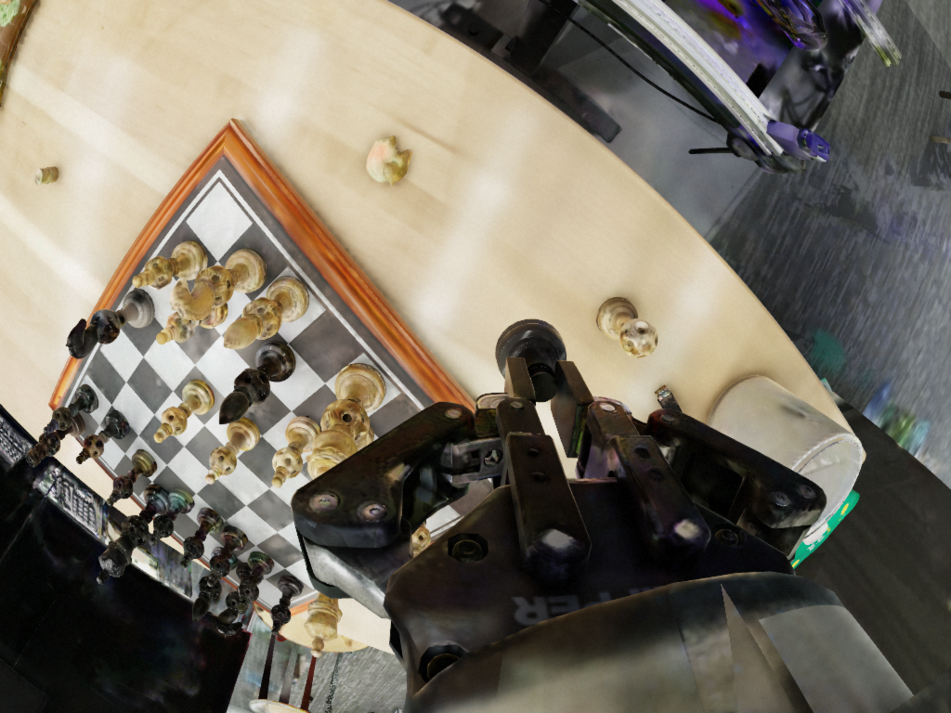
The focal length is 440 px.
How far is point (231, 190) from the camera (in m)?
0.24
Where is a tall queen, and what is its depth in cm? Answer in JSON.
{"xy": [353, 390], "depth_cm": 28.2}
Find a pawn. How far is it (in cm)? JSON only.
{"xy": [177, 498], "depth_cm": 33.2}
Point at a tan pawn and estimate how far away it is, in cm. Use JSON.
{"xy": [287, 465], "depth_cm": 26.9}
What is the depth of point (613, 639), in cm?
3.5
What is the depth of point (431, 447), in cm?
10.5
